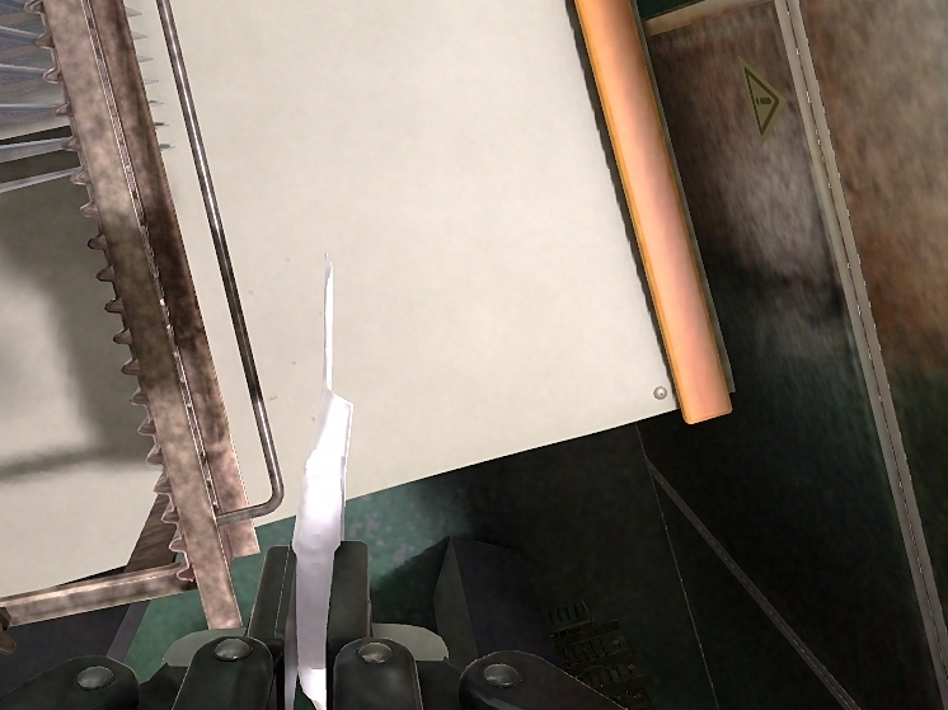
Please tell me the depth of the rusty metal rack at pixel (151, 230) as seen from the camera. Spell it out.
Four hundred seventy-seven millimetres

With depth held fixed, what translation aligns the gripper with the rusty metal rack at pixel (151, 230)? Spell it out.
Left by ninety-eight millimetres and up by thirty-six millimetres

